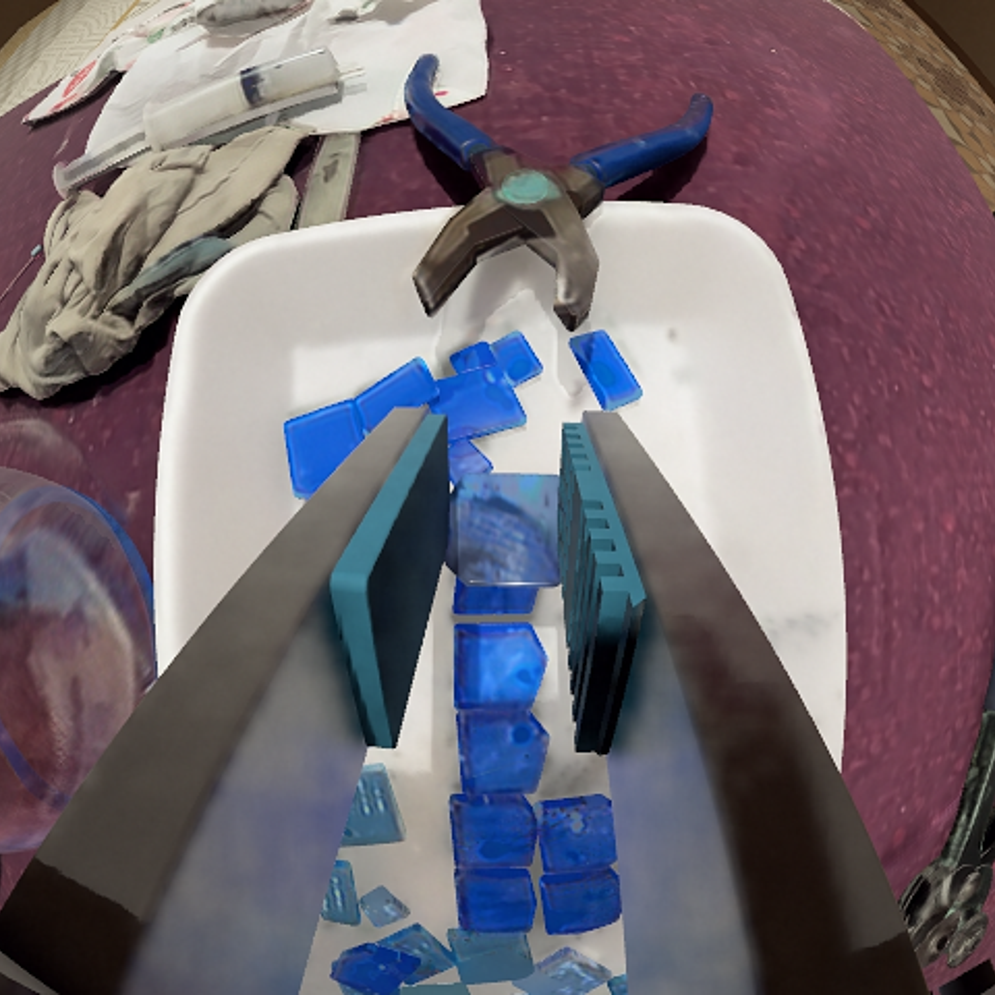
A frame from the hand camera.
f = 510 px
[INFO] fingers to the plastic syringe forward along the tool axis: 9.8 centimeters
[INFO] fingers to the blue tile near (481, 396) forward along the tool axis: 4.1 centimeters
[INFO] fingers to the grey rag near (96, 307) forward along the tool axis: 4.7 centimeters
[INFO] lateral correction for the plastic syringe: 10.1 centimeters left
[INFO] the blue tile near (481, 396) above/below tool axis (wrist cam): 0.3 centimeters up
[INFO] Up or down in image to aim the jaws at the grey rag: Up
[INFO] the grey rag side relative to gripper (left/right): Left
